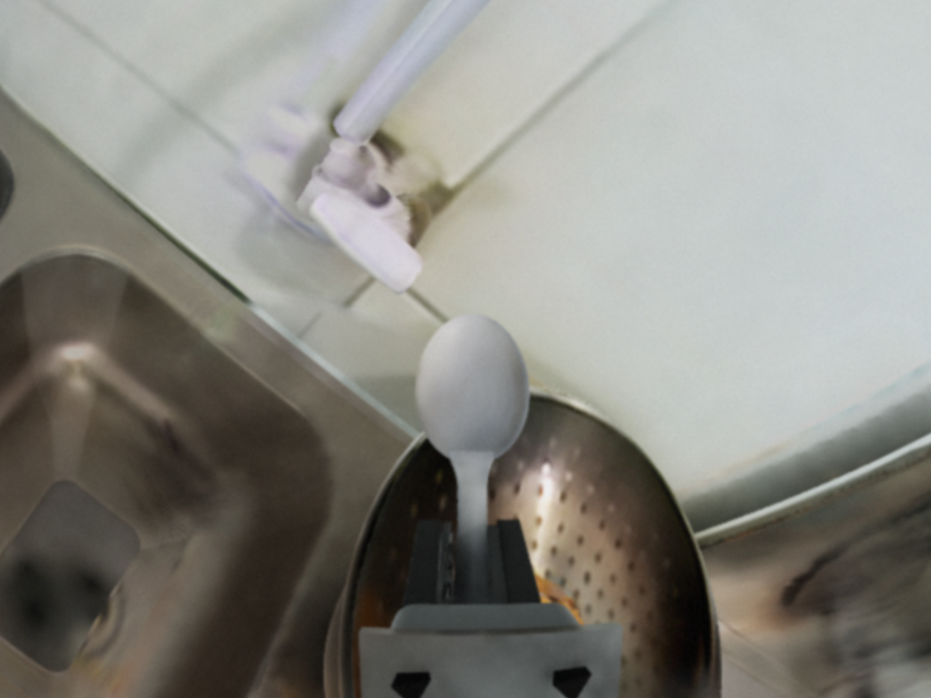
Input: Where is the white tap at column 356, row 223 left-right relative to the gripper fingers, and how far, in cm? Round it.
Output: 6 to the left
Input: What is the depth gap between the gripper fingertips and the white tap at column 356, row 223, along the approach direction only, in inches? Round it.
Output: 6
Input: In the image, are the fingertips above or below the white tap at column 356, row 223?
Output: below
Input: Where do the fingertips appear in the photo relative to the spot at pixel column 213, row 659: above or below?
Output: above
